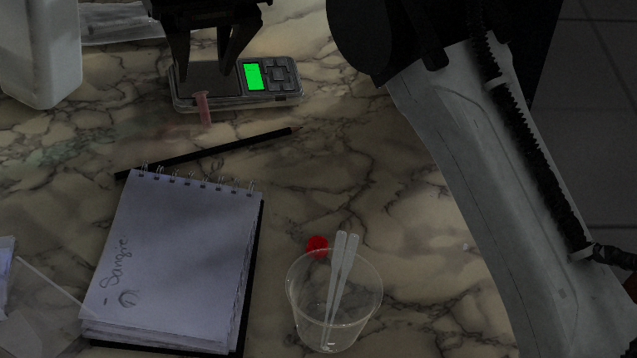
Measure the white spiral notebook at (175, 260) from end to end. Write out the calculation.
Physical span ≈ 11.6 cm
Edge pixels: (102, 251), (254, 271)
Apparent span = √((254 - 102)² + (271 - 251)²) = 153 px
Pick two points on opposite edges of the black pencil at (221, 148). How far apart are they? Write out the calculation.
Physical span ≈ 14.6 cm
Edge pixels: (147, 168), (302, 127)
Apparent span = √((302 - 147)² + (168 - 127)²) = 160 px
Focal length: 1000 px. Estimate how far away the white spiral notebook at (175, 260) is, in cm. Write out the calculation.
Depth = focal length · physical span / apparent span = 1000 · 11.6 / 153 = 75.8 cm
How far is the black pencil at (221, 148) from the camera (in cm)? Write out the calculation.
Depth = focal length · physical span / apparent span = 1000 · 14.6 / 160 = 91.2 cm
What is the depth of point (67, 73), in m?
0.882
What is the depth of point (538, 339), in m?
0.544
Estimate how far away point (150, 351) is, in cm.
70.3
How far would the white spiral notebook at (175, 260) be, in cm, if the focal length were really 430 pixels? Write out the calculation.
Depth = focal length · physical span / apparent span = 430 · 11.6 / 153 = 32.6 cm
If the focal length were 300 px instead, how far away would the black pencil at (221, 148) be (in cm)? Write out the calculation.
Depth = focal length · physical span / apparent span = 300 · 14.6 / 160 = 27.4 cm
